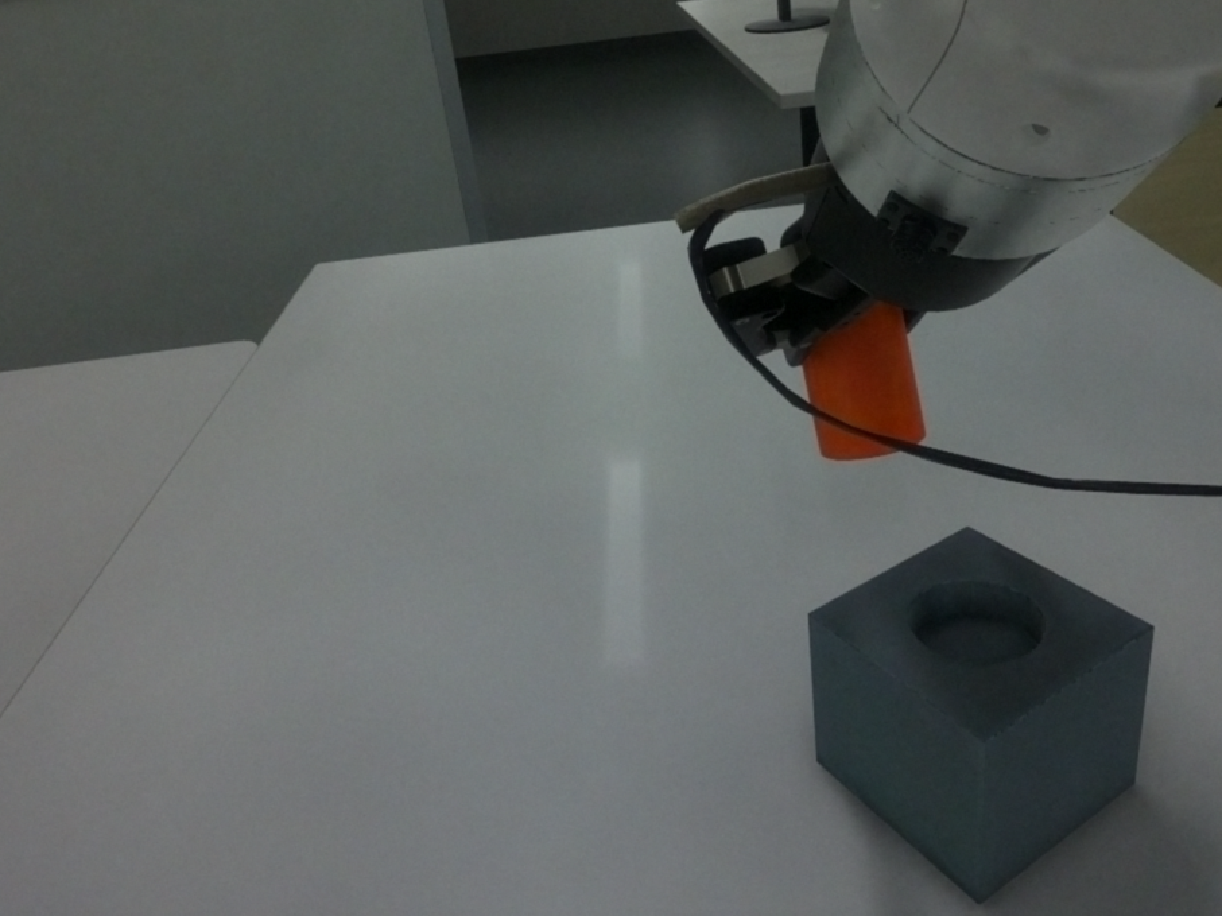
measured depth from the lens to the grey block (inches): 13.9
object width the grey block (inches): 4.9
